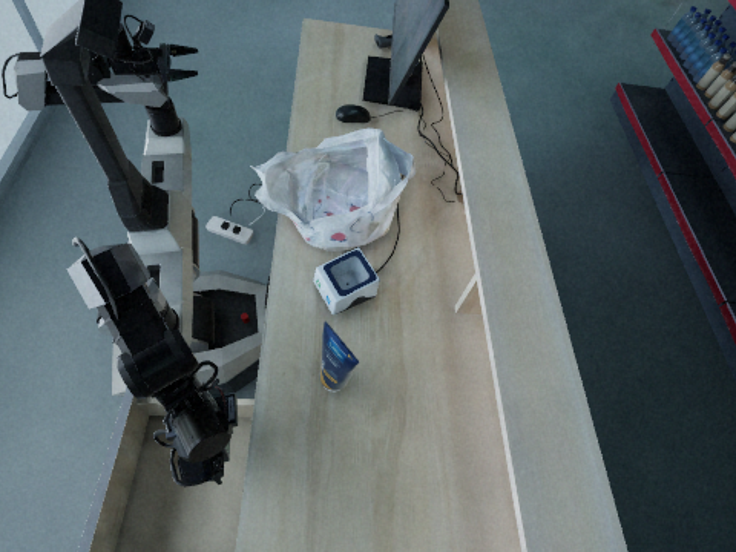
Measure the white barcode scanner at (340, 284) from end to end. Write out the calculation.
Physical size ≈ 12.5 cm
Edges: (320, 294), (372, 269)
Size in the image = √((372 - 320)² + (294 - 269)²) = 58 px
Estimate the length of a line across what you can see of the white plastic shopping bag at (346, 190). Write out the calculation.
Physical size ≈ 33.7 cm
Edges: (272, 211), (415, 172)
Size in the image = √((415 - 272)² + (211 - 172)²) = 148 px
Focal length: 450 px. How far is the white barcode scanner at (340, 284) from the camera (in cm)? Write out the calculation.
Distance from the camera = focal length · physical size / size in the image = 450 · 12.5 / 58 = 97.0 cm
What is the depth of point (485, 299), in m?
0.834
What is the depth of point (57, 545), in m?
1.495
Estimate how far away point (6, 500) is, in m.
1.538
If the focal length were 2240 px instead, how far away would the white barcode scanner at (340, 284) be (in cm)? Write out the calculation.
Distance from the camera = focal length · physical size / size in the image = 2240 · 12.5 / 58 = 482.8 cm
